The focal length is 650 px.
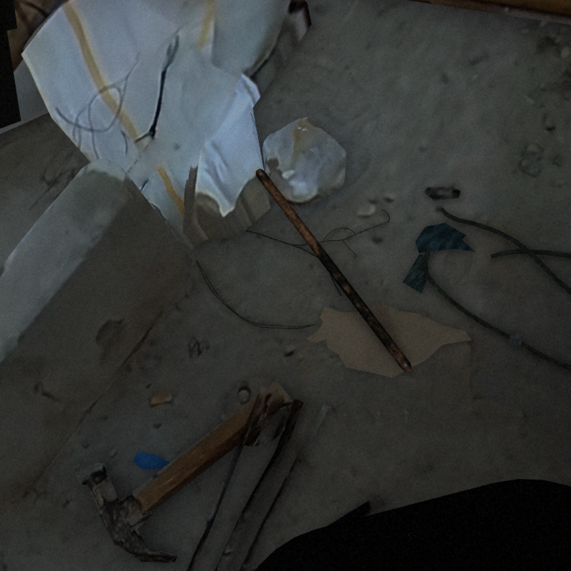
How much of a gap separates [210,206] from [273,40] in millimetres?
284

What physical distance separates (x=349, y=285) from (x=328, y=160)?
0.578ft

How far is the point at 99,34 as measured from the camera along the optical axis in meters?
0.898

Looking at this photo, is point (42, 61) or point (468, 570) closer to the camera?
point (468, 570)

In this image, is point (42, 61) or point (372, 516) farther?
point (42, 61)

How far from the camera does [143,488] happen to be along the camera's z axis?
2.323 feet

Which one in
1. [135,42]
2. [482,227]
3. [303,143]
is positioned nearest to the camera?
[482,227]

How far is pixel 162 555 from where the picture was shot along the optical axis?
0.681 metres

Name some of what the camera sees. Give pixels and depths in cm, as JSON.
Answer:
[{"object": "long narrow strips", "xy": [228, 473], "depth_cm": 68.1}, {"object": "rope", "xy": [447, 239], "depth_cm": 77.2}, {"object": "torn beige paper", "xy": [354, 334], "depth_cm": 75.6}, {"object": "long rusty metal strip", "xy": [351, 291], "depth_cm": 75.8}]

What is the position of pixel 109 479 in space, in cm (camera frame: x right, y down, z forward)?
(-19.9, 21.9, 73.3)

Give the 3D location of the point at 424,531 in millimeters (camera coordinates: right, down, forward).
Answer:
(78, 139, 367)

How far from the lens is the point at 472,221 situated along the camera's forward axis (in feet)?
2.566

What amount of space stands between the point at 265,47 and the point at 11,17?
69.2 centimetres

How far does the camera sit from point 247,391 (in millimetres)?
752

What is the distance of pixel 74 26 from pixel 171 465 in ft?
2.017

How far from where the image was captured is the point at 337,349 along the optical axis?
0.753 m

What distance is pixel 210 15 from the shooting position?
3.018ft

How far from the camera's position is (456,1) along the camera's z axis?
89.1 centimetres
